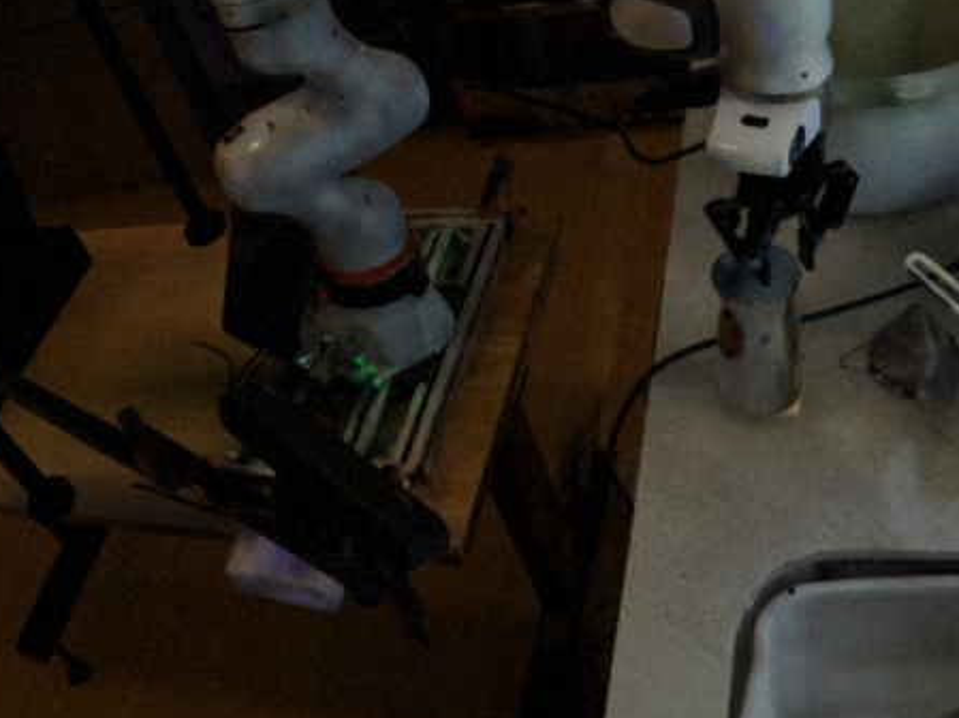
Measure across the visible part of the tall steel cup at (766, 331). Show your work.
Actual size: about 7.6 cm
Edge pixels: (717, 333), (800, 330)
Size in pixels = sqrt((800 - 717)^2 + (333 - 330)^2) = 83 px
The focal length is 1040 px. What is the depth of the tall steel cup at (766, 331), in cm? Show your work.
Depth = focal length * actual size / size in pixels = 1040 * 7.6 / 83 = 95.2 cm
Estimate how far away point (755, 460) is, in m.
0.983
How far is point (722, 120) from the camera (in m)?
0.736
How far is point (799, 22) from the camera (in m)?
0.667
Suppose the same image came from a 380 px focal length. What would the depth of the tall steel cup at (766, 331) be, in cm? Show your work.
Depth = focal length * actual size / size in pixels = 380 * 7.6 / 83 = 34.8 cm
